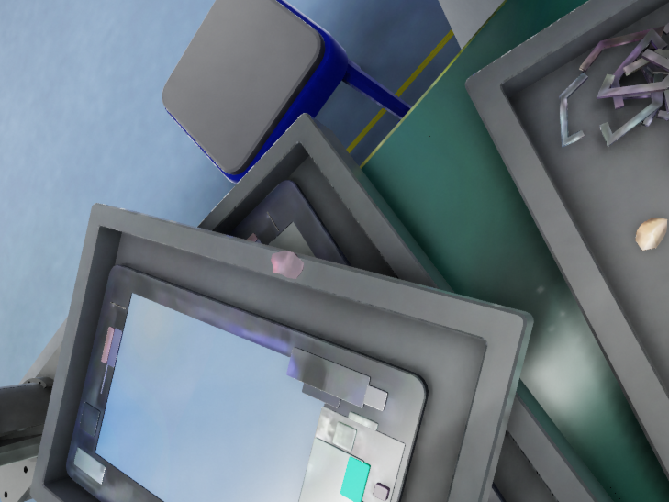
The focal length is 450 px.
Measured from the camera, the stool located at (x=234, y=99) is 74.7 cm away.
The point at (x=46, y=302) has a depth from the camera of 176.3 cm.
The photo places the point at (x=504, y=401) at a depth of 17.5 cm.
